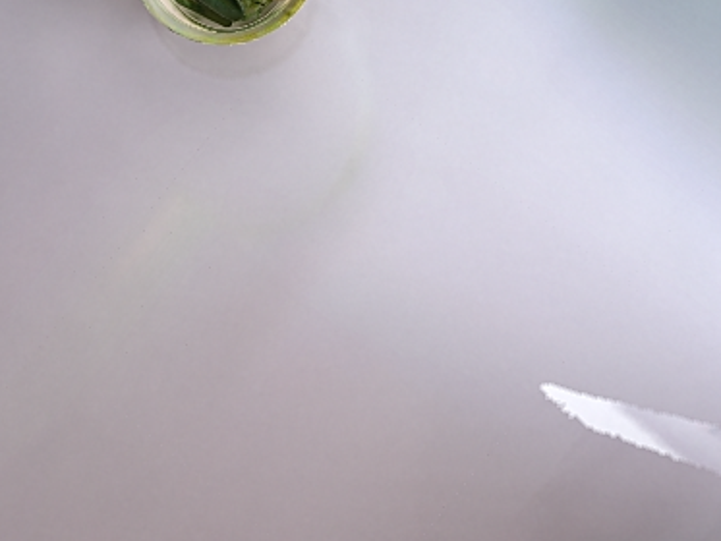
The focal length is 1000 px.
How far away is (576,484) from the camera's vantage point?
1963 mm

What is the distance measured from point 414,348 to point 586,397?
33.1 cm

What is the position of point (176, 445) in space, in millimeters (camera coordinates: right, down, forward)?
(-354, 340, 1914)

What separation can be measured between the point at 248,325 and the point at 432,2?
0.72 meters

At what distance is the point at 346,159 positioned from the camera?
1.97m

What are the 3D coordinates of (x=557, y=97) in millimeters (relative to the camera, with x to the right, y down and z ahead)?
(372, -332, 2002)

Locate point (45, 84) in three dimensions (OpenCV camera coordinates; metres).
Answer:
(-0.626, -0.373, 1.934)

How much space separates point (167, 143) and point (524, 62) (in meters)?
0.71

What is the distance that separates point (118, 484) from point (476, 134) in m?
0.97

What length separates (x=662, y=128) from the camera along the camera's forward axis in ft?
6.60

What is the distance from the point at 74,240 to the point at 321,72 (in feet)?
1.93

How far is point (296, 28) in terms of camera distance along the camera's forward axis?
1974mm

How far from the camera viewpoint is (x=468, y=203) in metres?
1.98

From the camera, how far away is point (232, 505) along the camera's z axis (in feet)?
6.28

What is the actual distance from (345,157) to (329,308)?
0.29m

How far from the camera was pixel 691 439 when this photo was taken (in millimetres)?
1983

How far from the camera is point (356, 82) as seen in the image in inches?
77.82

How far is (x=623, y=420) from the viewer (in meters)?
1.98
